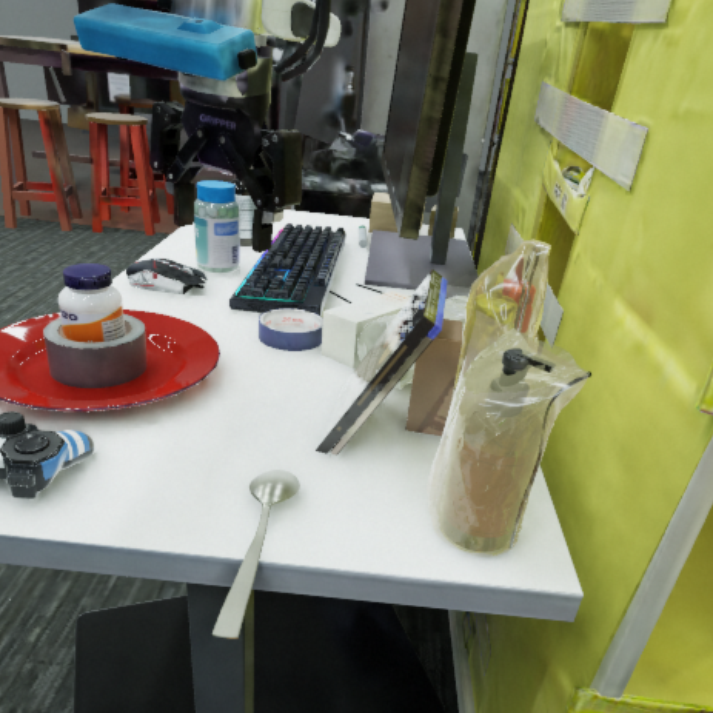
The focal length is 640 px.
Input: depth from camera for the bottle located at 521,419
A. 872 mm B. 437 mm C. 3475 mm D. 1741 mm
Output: B
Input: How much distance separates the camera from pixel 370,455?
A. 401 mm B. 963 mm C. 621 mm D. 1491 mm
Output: C
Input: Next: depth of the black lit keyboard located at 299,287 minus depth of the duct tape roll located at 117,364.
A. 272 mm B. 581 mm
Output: A
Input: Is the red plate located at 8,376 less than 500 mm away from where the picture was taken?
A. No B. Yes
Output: A
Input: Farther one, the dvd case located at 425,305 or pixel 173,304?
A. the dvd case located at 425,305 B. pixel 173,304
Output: B
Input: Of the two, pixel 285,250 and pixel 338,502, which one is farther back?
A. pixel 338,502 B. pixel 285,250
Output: B
